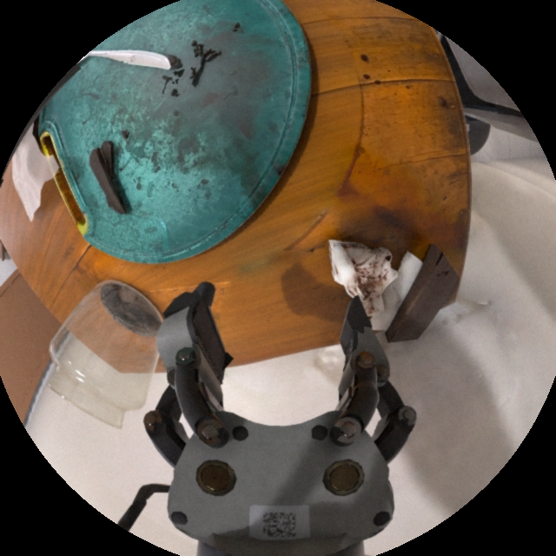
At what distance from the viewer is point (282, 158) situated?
4.94 inches

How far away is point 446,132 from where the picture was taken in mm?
102

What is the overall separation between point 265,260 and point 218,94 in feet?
0.497

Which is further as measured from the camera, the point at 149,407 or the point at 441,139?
the point at 149,407

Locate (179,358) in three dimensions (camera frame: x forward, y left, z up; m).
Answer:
(0.070, 0.039, -0.032)

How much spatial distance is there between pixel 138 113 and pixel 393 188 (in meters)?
0.225

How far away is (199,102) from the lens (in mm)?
100

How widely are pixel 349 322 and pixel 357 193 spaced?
0.361 ft

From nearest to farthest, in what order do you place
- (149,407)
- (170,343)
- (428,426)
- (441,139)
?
(170,343), (441,139), (428,426), (149,407)

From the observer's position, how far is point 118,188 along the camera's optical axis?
0.137 meters

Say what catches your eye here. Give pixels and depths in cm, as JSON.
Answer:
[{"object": "stained crumpled tissue", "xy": [361, 279], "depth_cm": 18.4}, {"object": "large glass jar", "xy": [89, 354], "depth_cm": 12.6}, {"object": "dark brown block", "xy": [429, 284], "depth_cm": 17.1}]

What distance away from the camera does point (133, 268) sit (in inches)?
7.99

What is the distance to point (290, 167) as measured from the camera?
0.459ft

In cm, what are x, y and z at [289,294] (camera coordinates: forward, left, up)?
(22.2, -1.3, -1.8)

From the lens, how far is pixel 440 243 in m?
0.175

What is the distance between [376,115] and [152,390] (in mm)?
658

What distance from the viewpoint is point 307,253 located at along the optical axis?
18.9 centimetres
